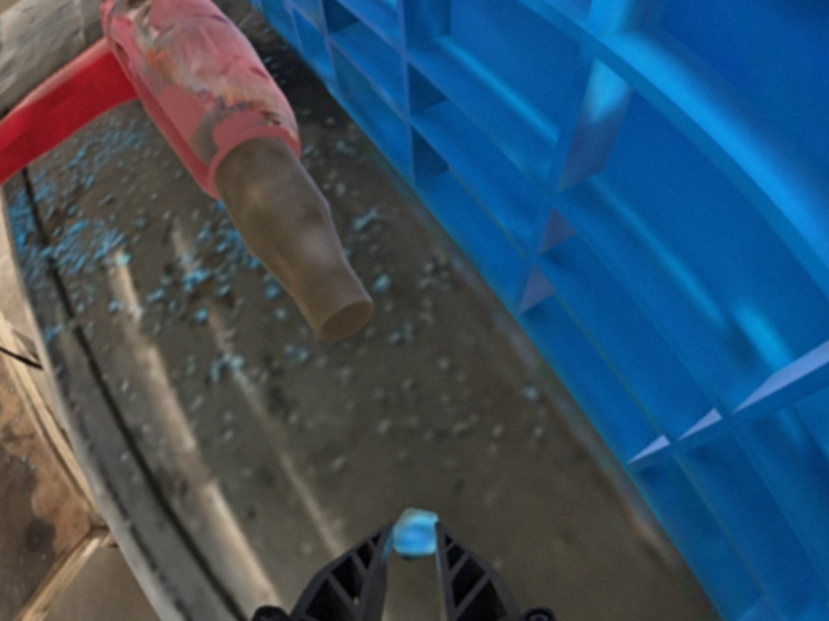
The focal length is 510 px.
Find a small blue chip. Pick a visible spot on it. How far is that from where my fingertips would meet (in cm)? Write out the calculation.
Where the fingertips would meet: at (414, 526), depth ~ 16.5 cm
Small blue chip: at (414, 538), depth ~ 16.2 cm
Ahead = object depth - fingertip depth = 16.2 - 16.5 = -0.3 cm
Right of the fingertips ~ 0.0 cm
Down from the fingertips ~ 0.3 cm
Total distance = sqrt(ahead**2 + right**2 + down**2) = sqrt((-0.3)**2 + 0.0**2 + 0.3**2) = 0.4 cm
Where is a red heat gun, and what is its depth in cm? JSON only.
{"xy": [252, 164], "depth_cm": 16.9}
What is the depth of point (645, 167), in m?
0.100
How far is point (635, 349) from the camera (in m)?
0.129
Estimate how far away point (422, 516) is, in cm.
16.4
